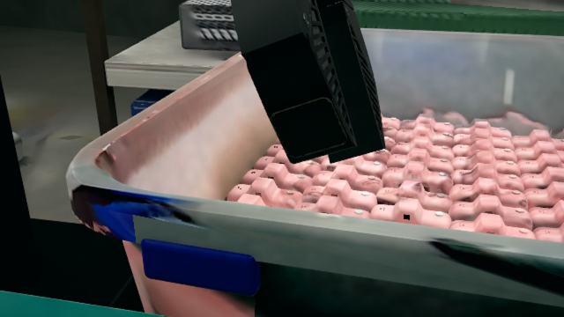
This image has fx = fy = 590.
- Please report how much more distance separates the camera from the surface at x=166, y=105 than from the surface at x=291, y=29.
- Around 33.6 cm deeper.
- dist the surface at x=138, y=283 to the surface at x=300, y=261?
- Approximately 16.2 cm.
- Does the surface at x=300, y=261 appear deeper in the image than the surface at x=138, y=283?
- No.
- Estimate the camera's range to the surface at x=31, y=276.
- Estimated at 109.2 cm.
